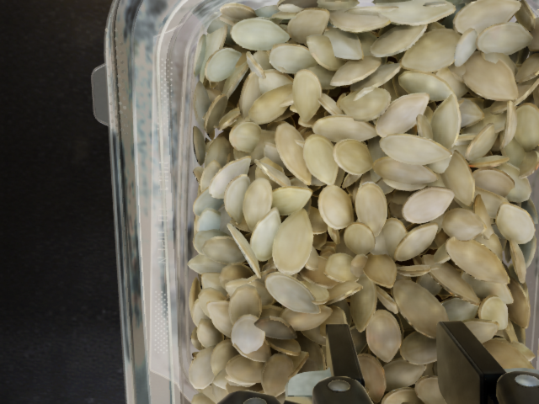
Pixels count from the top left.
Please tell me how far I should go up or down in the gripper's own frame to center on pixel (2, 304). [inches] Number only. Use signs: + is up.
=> -0.5
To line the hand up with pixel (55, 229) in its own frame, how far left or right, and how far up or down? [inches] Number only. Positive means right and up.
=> [-5.0, 0.8]
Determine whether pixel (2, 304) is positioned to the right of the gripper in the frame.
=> nope
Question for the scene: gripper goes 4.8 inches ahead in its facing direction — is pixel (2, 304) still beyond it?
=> nope
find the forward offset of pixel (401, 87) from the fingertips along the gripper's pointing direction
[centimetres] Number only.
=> 2.0
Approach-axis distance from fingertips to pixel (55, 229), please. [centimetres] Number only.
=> 6.5
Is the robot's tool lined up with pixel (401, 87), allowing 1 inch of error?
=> nope
